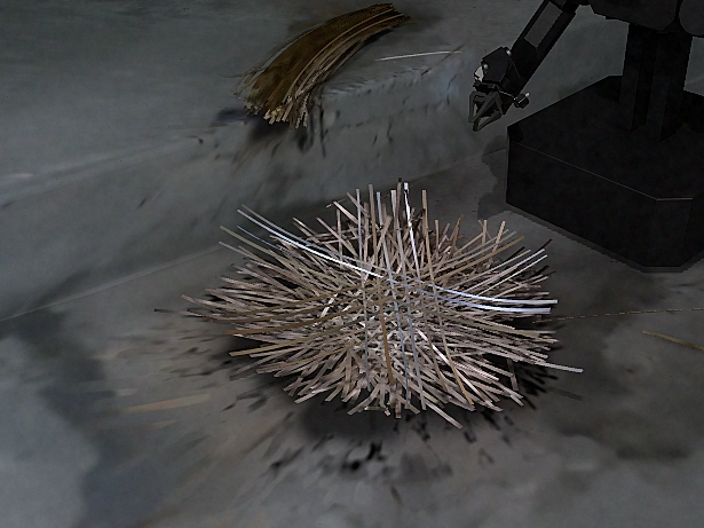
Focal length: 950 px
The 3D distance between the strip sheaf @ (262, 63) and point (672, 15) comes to 1.13 metres.
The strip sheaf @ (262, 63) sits 2.79 metres from the camera.
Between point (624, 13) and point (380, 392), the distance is 1.17 metres.
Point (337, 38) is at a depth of 3.03 metres.
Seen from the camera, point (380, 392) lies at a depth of 2.08 metres.
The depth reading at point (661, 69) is 2.58 metres.
